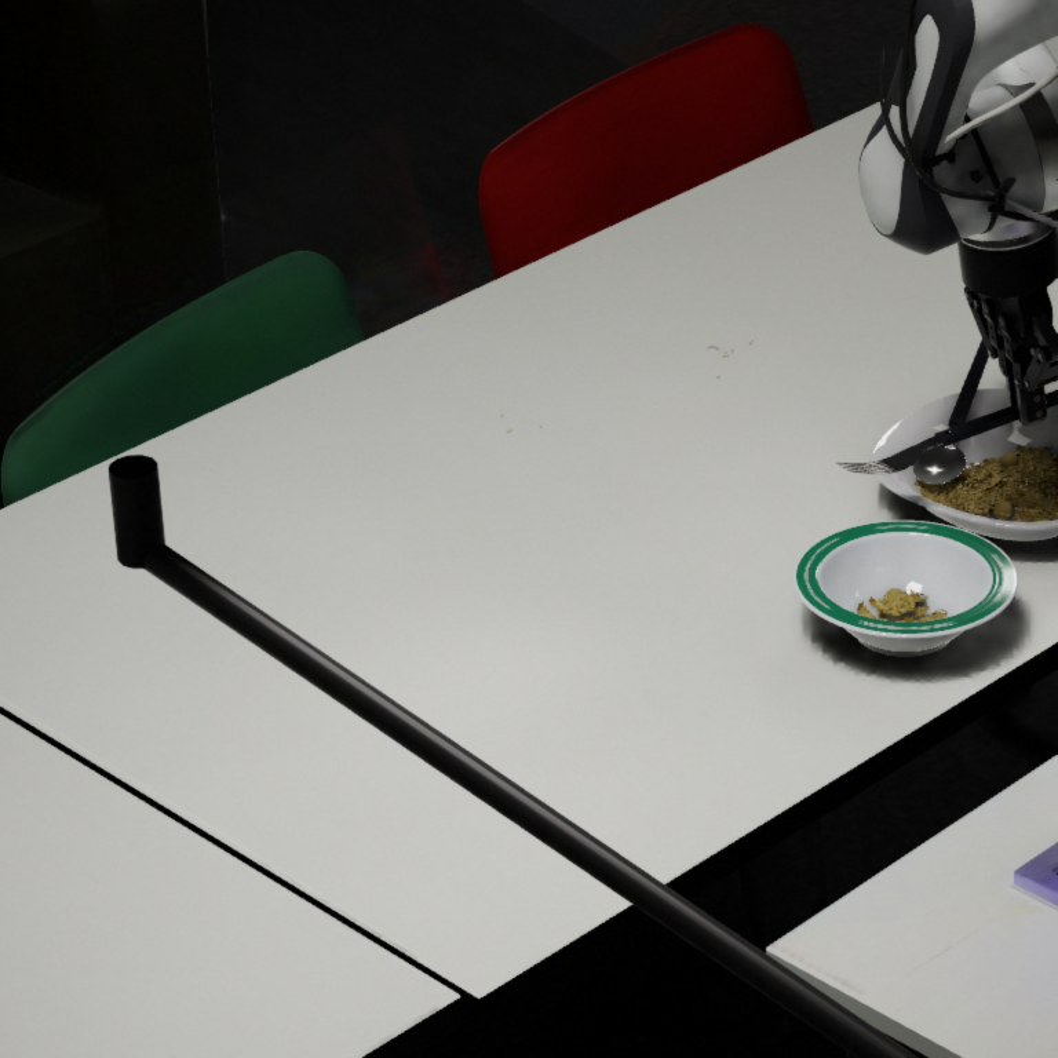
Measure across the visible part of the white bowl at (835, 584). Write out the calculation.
Actual span: about 16.3 cm
Opposite edges: (795, 588), (1016, 588)
Span in pixels = 1016 - 795 = 221 px
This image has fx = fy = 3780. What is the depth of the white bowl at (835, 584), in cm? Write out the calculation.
Distance from the camera = focal length * actual span / span in pixels = 3780 * 16.3 / 221 = 278.8 cm
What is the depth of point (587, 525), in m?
2.98
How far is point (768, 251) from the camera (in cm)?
339.2
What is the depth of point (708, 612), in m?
2.86
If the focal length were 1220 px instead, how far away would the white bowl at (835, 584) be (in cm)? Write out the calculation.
Distance from the camera = focal length * actual span / span in pixels = 1220 * 16.3 / 221 = 90.0 cm
